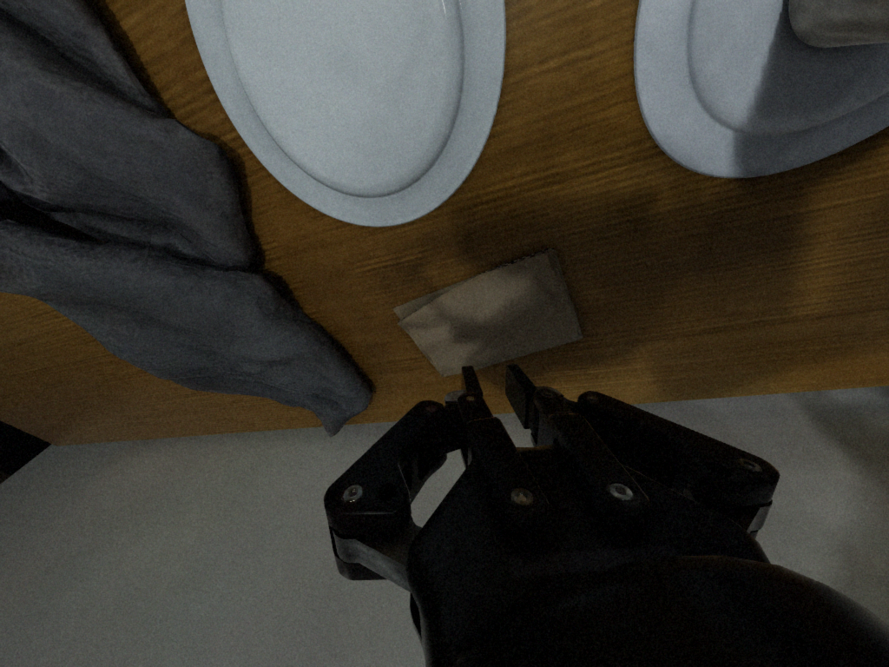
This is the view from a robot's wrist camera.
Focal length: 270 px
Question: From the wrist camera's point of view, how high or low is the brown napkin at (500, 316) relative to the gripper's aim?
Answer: up by 0.7 inches

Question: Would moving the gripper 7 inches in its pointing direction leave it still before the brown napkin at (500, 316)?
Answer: no

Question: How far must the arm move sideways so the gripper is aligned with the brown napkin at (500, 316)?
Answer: right by 1.3 inches

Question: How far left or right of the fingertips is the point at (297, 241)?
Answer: left by 6.1 inches

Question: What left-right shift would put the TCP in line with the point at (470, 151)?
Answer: left by 0.3 inches

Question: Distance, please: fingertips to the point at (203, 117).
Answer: 10.6 inches

